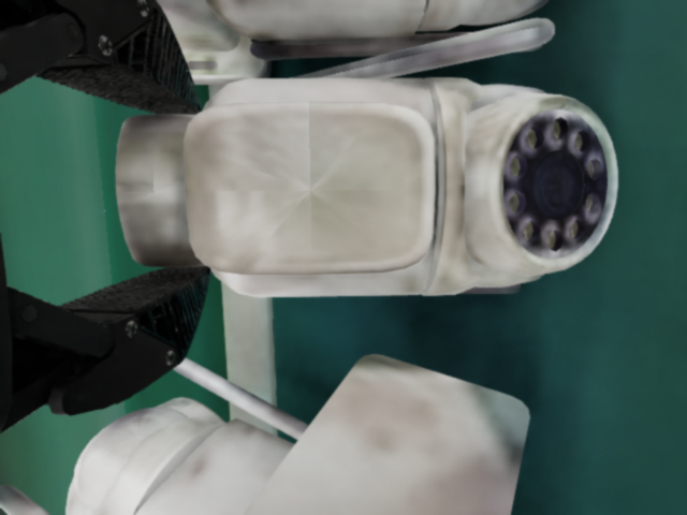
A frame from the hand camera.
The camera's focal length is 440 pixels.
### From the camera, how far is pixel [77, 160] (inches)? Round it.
14 in.

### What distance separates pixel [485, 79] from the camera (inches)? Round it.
8 in.

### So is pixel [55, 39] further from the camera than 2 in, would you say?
Yes.

